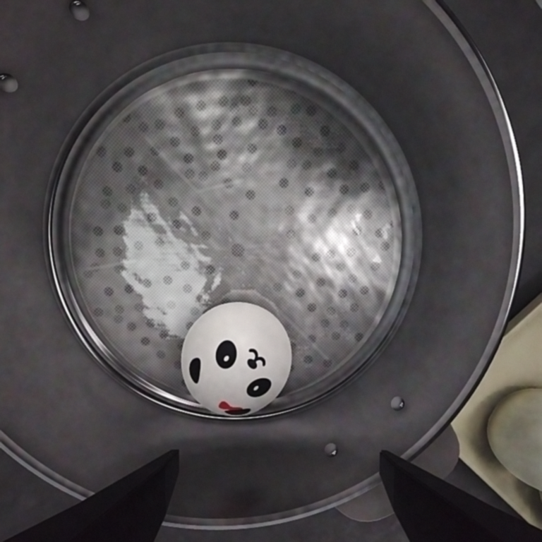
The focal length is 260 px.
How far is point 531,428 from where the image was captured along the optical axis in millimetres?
169

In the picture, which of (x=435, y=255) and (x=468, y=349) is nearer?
(x=468, y=349)

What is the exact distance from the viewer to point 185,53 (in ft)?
0.487

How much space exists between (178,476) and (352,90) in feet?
0.770

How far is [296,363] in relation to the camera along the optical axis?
0.610 feet

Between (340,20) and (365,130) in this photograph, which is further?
(365,130)

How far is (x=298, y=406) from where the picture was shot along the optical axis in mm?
180

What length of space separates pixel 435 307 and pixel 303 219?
0.307 feet

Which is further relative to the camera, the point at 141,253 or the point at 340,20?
the point at 141,253

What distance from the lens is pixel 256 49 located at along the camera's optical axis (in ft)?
0.487

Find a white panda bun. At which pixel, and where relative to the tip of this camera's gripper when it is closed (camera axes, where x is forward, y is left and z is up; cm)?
(239, 377), offset (3.5, 2.0, 1.5)

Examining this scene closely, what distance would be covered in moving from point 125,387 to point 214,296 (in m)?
0.084

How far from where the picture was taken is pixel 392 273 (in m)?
0.177

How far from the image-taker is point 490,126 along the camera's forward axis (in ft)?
0.328

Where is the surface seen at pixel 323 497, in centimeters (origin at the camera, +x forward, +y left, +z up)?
(11.8, -2.4, -10.3)

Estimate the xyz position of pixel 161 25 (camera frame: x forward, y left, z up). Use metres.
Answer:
(0.128, 0.055, 0.122)

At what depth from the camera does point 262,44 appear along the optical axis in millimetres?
145
